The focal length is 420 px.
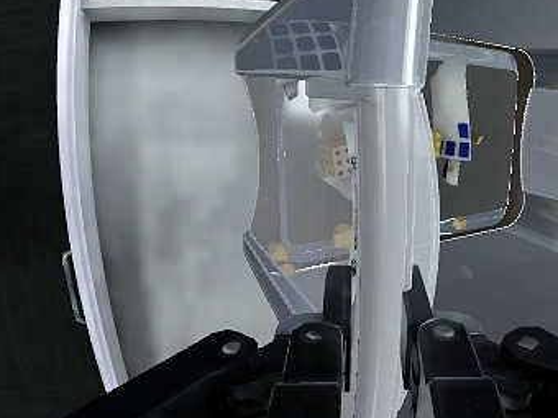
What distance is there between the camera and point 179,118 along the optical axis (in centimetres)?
53.9

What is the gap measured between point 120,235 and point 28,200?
77.3 cm

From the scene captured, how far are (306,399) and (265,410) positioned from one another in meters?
0.031

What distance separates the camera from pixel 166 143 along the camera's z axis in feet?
1.779

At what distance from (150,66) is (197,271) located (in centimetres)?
29.1

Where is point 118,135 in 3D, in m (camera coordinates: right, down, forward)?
(-0.210, -0.095, 0.519)

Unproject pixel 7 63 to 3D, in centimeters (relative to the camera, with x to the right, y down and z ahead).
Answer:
(-79.1, -40.9, 99.0)

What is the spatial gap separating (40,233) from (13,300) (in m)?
0.248

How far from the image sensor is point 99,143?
1.682ft

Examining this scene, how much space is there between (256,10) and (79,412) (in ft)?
1.531

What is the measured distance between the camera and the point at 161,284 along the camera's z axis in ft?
1.931

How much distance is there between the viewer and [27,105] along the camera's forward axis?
1.043 metres

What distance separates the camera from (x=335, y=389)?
0.215ft

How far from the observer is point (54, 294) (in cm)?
119.8

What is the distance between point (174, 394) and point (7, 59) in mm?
1278

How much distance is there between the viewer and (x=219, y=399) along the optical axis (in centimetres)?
9.5

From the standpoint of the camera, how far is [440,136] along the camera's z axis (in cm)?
39.8

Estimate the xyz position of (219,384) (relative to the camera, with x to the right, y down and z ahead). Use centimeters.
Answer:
(-1.3, 3.6, 8.1)
